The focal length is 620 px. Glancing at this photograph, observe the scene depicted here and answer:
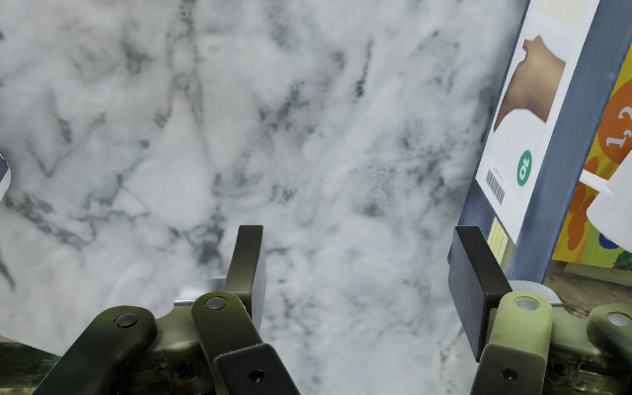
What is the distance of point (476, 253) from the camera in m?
0.17

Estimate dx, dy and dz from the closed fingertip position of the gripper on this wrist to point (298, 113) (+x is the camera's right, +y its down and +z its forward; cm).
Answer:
(-2.2, -6.1, 14.4)

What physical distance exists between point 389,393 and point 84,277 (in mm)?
210

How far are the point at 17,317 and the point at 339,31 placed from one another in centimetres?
26.3

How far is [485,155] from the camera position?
1.094 feet

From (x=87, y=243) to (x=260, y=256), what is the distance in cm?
23.0

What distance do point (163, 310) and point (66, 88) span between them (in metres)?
0.14

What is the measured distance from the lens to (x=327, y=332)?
395mm

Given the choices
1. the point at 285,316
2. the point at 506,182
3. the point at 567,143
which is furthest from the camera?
the point at 285,316

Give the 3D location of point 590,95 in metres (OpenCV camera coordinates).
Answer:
(0.099, -0.037, 0.225)

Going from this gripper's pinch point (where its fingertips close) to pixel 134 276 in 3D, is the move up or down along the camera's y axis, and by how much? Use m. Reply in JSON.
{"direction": "down", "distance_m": 0.032}

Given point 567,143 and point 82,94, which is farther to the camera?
point 82,94

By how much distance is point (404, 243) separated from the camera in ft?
1.21

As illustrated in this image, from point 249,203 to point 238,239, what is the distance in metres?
0.18

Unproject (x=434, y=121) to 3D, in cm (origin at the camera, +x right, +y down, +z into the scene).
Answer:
(6.5, -4.1, 33.8)

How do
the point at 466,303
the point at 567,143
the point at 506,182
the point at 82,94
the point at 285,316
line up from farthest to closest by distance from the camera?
the point at 285,316 > the point at 82,94 > the point at 506,182 > the point at 567,143 > the point at 466,303

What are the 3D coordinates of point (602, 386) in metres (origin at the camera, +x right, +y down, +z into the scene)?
(0.063, 0.042, 0.138)

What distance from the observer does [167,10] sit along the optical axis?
0.31 m

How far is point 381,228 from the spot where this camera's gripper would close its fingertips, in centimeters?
17.6

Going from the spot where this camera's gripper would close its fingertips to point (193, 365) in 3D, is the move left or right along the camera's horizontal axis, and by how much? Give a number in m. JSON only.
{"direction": "left", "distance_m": 0.041}

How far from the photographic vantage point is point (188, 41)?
0.32 meters

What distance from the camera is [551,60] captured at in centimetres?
26.5

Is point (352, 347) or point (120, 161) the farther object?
point (352, 347)

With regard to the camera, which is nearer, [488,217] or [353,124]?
[488,217]

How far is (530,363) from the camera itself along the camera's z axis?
4.60 inches

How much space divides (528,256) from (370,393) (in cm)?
19.8

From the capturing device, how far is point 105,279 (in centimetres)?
37.6
